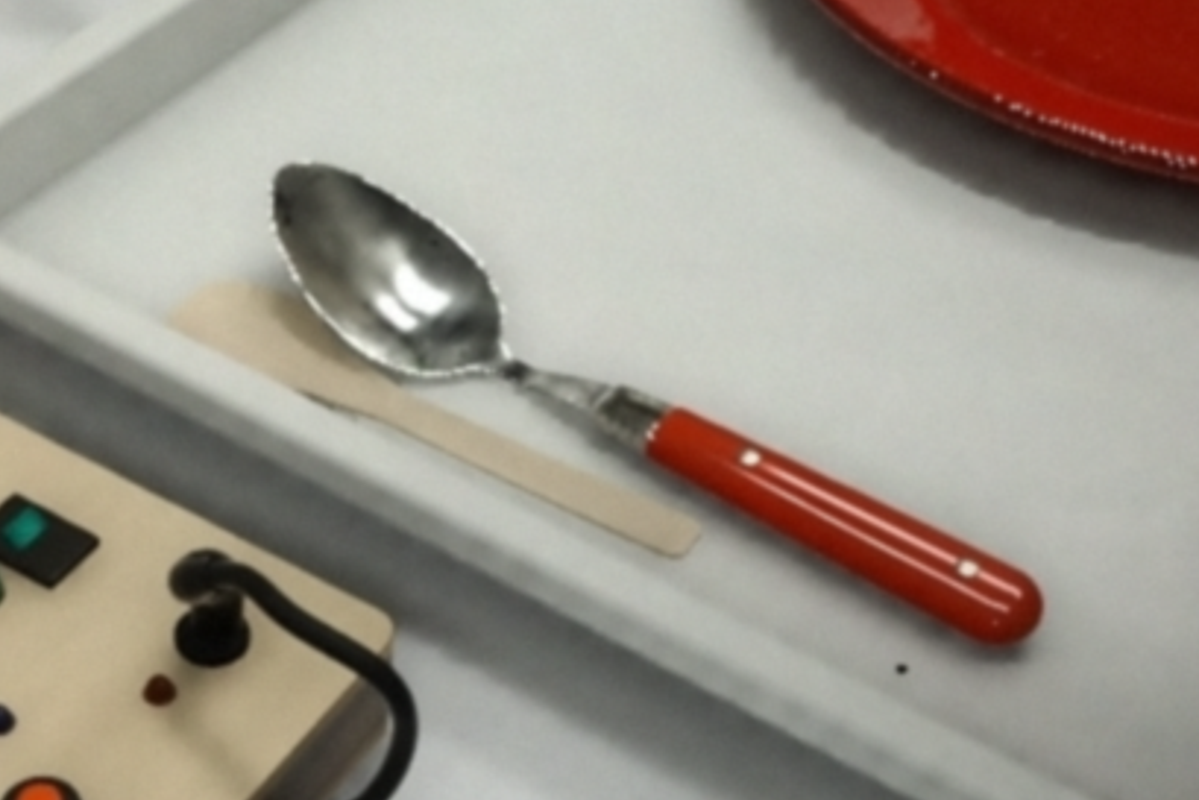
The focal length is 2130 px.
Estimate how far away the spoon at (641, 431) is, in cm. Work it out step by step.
Physical size: about 18.6 cm
Edges: (270, 208), (1001, 647)
Apparent size = sqrt((1001 - 270)^2 + (647 - 208)^2) = 853 px
Distance from the camera = focal length * physical size / apparent size = 2130 * 18.6 / 853 = 46.4 cm
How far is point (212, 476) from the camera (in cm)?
46.3
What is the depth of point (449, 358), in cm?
47.9
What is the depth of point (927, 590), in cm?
42.5
